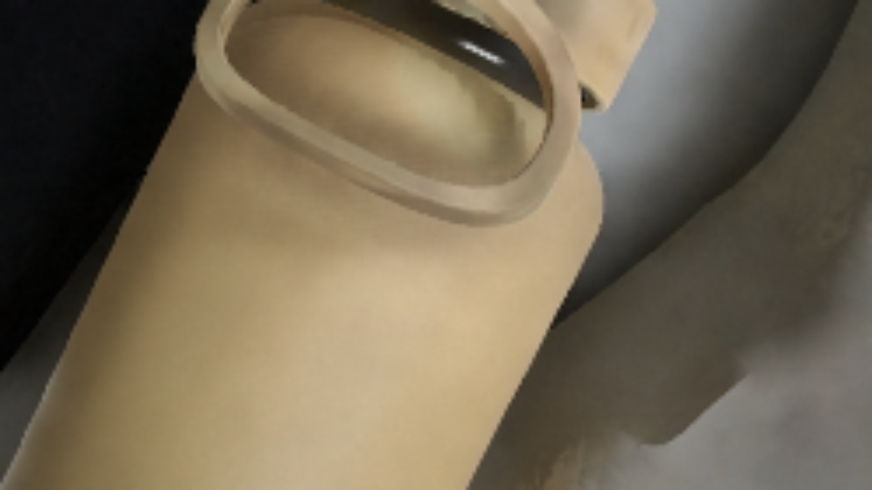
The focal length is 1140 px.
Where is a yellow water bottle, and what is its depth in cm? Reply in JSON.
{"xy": [257, 393], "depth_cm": 20.5}
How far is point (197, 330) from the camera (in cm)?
20.8
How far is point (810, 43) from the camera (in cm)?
28.8
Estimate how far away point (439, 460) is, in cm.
22.1
